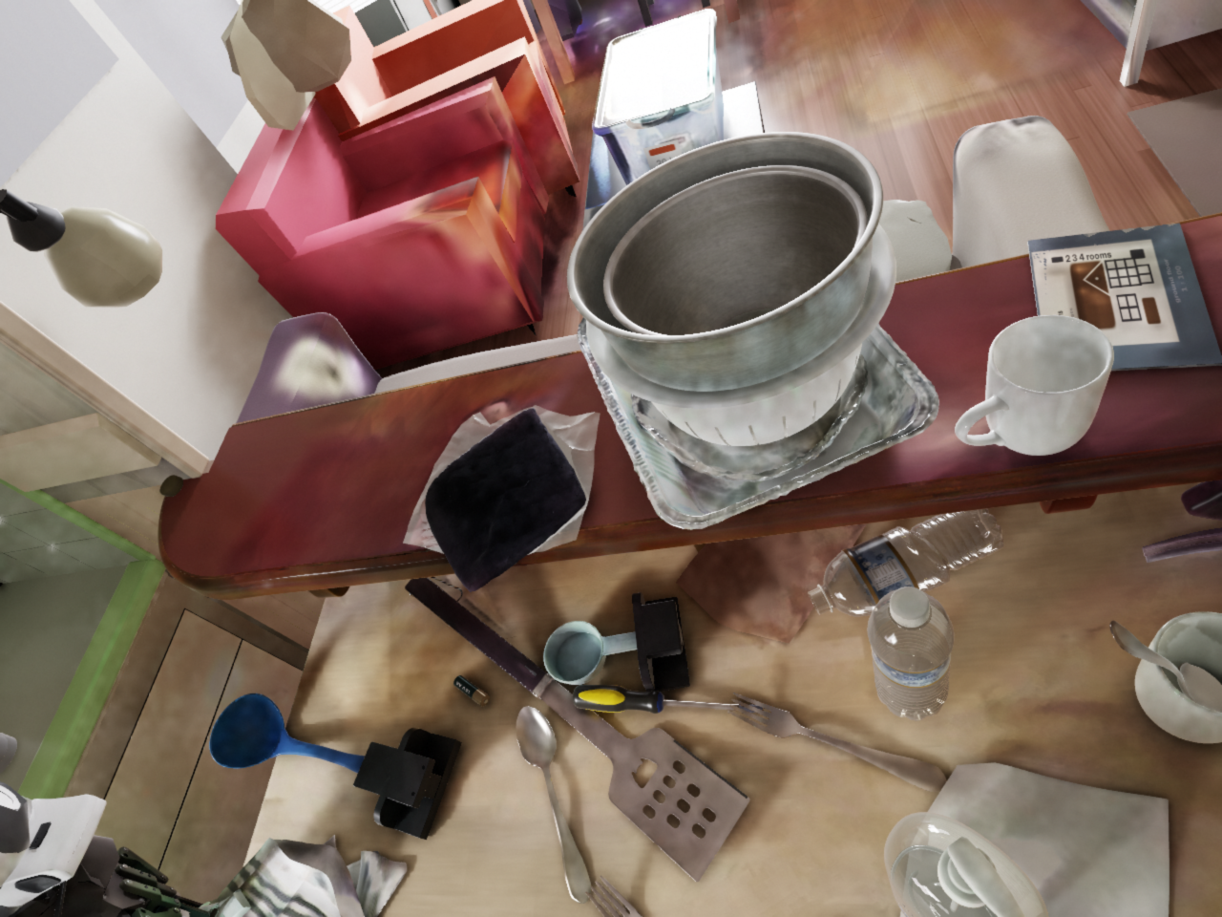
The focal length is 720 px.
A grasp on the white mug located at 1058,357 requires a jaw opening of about 8.9 cm.
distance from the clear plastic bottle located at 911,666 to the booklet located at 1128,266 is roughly 45.1 cm
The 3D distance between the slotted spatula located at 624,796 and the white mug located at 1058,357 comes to 56.4 cm.
